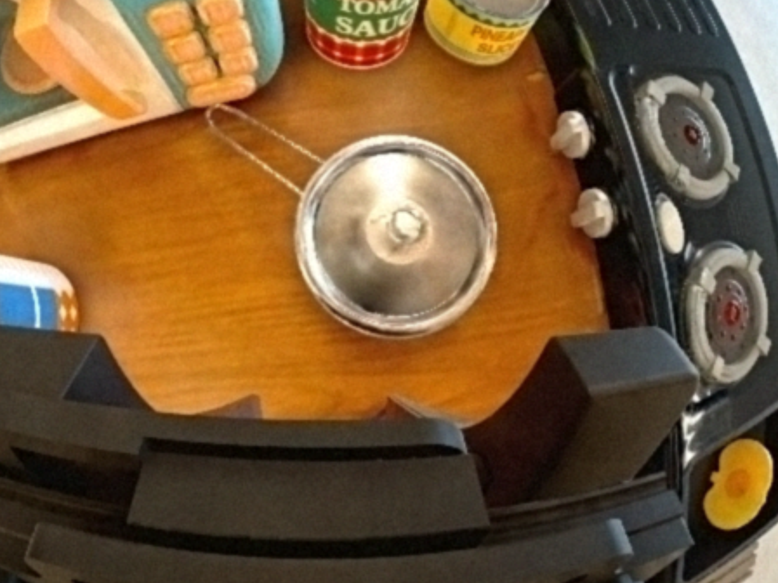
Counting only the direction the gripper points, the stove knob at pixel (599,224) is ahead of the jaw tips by 9 centimeters.
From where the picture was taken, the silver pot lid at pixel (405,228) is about 20 centimeters away.
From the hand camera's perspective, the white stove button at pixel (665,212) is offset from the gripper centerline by 4 centimeters up.
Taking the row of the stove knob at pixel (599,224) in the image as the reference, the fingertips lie below it.
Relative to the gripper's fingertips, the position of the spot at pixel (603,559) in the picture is lower.
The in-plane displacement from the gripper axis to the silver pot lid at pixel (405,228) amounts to 4 centimeters to the right and 3 centimeters up.
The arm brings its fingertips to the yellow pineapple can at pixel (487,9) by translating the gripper 9 centimeters to the right, 13 centimeters up and 14 centimeters forward.
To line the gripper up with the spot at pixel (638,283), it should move 17 centimeters to the right and 0 centimeters up.
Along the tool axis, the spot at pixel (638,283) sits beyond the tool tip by 6 centimeters.
